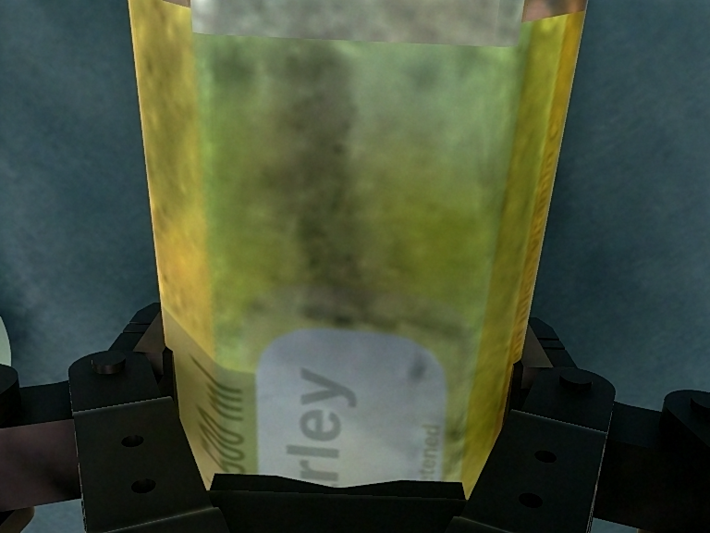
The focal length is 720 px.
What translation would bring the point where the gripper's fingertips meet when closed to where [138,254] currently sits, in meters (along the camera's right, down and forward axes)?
(-0.049, -0.018, 0.015)

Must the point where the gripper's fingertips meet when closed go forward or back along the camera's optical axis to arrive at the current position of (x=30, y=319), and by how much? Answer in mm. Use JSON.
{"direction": "forward", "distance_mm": 25}

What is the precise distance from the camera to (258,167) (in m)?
0.092

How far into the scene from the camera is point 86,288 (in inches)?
6.87

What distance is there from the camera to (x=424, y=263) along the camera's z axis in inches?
3.89

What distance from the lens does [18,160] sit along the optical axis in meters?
0.159

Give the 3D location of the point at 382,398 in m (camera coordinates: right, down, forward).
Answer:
(0.004, 0.020, 0.110)

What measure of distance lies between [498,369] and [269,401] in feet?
0.122

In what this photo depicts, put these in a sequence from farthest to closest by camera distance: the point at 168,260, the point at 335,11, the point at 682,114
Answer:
1. the point at 682,114
2. the point at 168,260
3. the point at 335,11

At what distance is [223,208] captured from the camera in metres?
0.095

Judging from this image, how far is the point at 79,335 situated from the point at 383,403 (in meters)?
0.102

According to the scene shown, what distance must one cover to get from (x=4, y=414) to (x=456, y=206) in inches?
2.78

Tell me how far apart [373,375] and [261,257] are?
0.083 feet

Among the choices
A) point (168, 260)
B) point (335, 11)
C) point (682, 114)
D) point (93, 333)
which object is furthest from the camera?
point (93, 333)

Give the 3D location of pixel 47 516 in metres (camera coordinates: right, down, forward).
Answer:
(-0.091, 0.074, 0.213)

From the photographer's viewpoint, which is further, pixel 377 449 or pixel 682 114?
pixel 682 114

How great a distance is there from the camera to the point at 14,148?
0.516 ft

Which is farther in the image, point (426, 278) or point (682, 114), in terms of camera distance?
point (682, 114)

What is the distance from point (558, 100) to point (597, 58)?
5.8cm

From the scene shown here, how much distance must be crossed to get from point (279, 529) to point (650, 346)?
0.132 meters

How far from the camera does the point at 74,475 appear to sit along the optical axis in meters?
0.109

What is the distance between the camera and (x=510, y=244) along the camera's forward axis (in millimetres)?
103

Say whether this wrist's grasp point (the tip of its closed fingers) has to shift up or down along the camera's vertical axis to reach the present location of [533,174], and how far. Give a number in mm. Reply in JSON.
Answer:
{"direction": "up", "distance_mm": 27}

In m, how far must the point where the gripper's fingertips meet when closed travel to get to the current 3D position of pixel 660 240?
0.077

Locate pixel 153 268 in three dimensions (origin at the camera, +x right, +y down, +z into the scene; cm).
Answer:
(-4.8, 0.1, 17.2)

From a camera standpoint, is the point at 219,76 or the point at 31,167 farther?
the point at 31,167

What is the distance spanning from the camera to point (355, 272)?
0.100 meters
